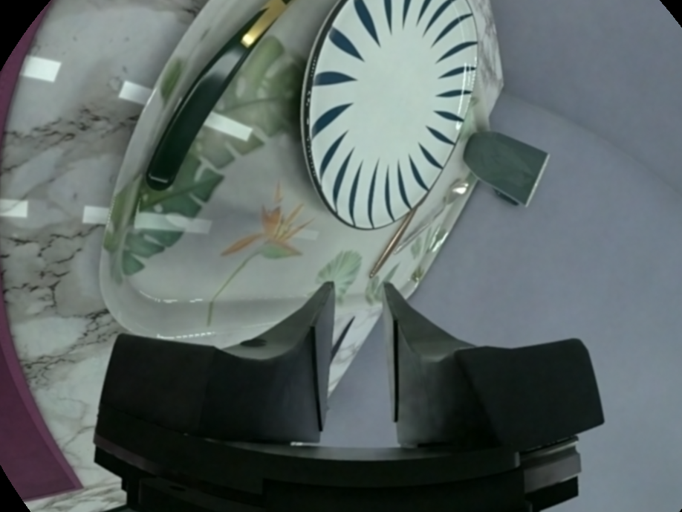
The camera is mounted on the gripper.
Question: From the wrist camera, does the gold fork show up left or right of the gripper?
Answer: left

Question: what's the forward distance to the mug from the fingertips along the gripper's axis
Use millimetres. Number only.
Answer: 214

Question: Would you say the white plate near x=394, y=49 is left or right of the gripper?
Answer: right

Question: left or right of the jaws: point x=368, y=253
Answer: right

